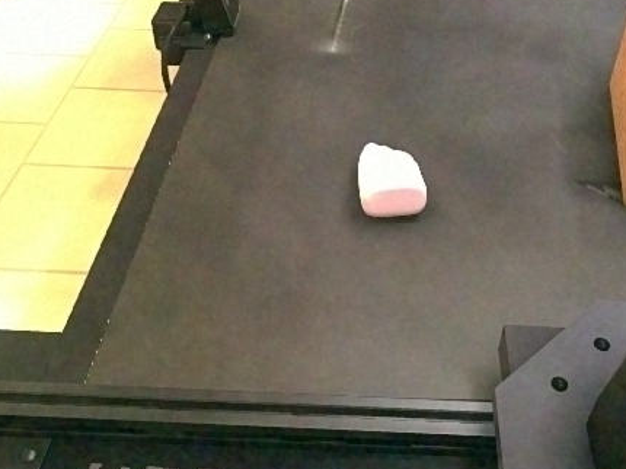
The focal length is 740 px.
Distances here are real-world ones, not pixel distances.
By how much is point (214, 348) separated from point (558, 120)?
333mm

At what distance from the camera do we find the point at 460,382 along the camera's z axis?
1.280 feet

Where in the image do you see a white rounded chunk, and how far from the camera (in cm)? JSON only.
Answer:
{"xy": [399, 190], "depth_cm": 47.0}

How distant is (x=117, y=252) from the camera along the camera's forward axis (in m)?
0.47

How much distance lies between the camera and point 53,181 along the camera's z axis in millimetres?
1751

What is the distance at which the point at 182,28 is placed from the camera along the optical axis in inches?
26.63

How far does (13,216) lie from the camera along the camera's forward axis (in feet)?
5.45

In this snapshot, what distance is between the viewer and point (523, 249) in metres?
0.46

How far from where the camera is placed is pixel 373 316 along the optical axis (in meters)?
0.42

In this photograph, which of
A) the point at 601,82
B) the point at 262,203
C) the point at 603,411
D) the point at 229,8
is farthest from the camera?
the point at 229,8

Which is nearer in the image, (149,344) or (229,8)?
(149,344)

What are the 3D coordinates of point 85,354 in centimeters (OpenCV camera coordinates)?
(-12.4, 6.5, 41.3)

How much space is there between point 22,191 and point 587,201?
1492 mm

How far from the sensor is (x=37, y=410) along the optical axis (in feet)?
1.19

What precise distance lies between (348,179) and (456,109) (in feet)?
0.41

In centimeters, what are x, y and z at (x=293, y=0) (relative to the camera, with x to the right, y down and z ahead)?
(-1.9, -23.1, 73.1)

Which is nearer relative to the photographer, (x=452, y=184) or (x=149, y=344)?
(x=149, y=344)

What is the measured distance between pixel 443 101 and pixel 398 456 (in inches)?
12.77
